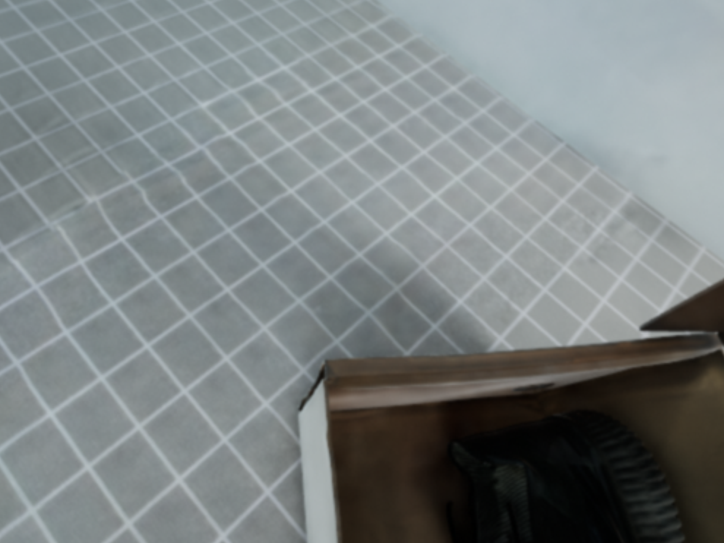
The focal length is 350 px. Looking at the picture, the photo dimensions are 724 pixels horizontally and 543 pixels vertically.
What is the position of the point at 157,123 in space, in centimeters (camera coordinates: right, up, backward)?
(-21.5, 14.4, -35.8)

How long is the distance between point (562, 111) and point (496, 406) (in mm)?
394

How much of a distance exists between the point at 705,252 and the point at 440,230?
0.307 metres

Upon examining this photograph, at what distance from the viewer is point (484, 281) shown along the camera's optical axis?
35.8 centimetres

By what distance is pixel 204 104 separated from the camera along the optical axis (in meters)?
0.387

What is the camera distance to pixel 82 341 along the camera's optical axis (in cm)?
23.0

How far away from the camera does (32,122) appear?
0.321 metres

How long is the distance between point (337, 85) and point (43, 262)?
0.363 meters

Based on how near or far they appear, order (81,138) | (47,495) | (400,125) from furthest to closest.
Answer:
(400,125)
(81,138)
(47,495)

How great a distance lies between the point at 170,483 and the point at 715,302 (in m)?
0.306

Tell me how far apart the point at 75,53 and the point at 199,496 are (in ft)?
1.547

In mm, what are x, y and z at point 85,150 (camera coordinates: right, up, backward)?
(-268, 111, -319)

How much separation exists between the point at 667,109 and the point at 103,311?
584 millimetres

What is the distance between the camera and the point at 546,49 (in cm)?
49.5

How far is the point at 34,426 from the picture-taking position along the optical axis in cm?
19.2

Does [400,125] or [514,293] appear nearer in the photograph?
[514,293]

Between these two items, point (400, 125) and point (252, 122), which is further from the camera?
point (400, 125)

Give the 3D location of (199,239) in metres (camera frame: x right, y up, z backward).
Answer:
(-0.150, 0.024, -0.302)

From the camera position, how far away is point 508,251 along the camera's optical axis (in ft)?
1.265

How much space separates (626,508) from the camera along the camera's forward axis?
0.190m

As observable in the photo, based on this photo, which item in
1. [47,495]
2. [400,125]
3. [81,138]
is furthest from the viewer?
[400,125]

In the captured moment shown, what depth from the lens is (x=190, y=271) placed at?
0.929 ft
